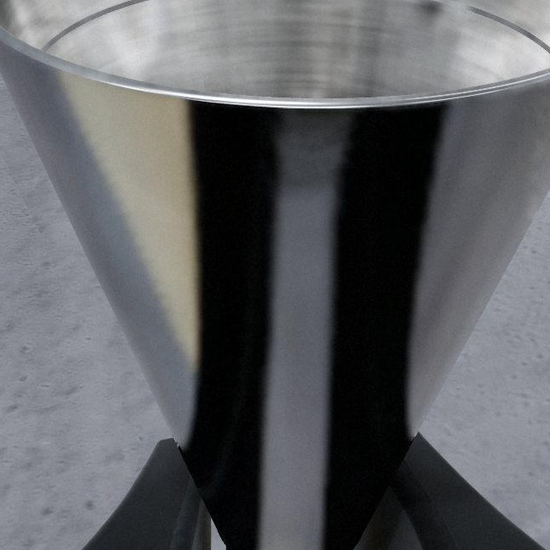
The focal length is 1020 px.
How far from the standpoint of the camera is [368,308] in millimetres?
68

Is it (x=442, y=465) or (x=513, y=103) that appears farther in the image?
(x=442, y=465)

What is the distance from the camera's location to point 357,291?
66 mm

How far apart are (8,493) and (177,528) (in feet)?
0.64

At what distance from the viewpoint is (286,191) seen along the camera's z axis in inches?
2.31

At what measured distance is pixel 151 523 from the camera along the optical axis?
0.309ft

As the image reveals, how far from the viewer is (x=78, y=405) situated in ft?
1.01

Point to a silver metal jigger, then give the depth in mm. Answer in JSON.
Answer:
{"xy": [374, 123], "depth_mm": 55}

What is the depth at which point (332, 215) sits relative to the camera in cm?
6.0

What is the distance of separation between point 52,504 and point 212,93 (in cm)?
23.6

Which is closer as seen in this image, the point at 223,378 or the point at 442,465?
the point at 223,378

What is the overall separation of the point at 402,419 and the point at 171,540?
0.02 metres

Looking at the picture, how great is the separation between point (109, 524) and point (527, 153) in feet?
0.18

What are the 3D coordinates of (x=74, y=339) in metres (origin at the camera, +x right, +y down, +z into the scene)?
(-0.066, 0.021, 0.336)

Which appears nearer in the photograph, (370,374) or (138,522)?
(370,374)

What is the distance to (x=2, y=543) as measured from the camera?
0.26 meters

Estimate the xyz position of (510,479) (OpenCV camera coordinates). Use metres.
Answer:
(0.066, 0.057, 0.283)

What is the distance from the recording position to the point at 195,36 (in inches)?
3.70
